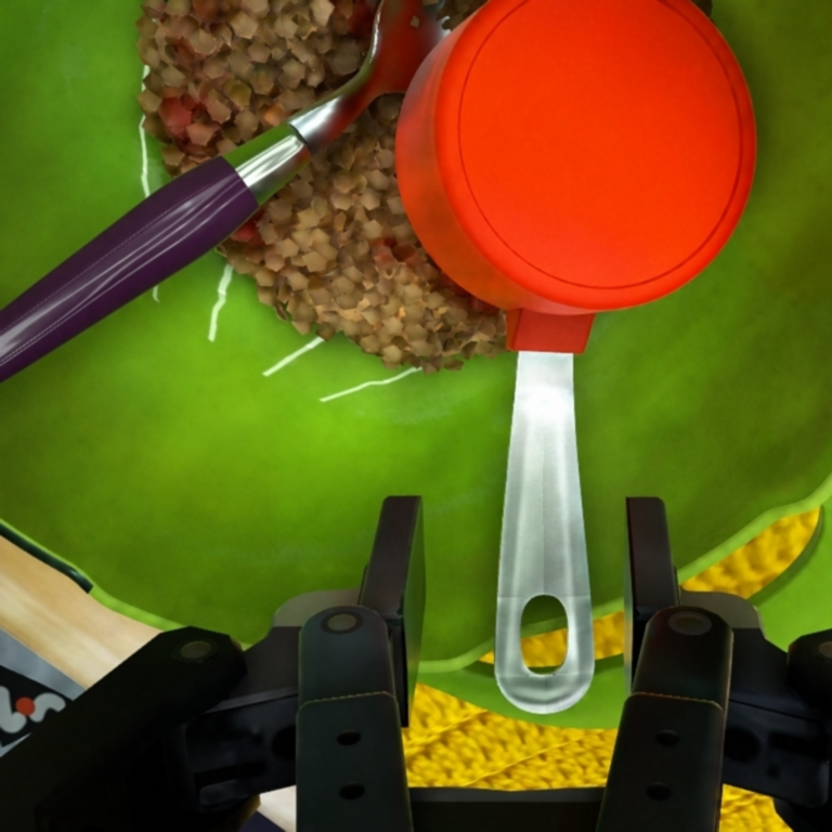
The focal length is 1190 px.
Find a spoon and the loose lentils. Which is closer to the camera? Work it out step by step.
Spoon: at (174, 217), depth ≈ 21.0 cm
Loose lentils: at (401, 283), depth ≈ 26.6 cm
Comparison: 21.0 < 26.6
Answer: spoon
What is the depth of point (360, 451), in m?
0.27
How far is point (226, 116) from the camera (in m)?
0.25
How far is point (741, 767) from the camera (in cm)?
16.1
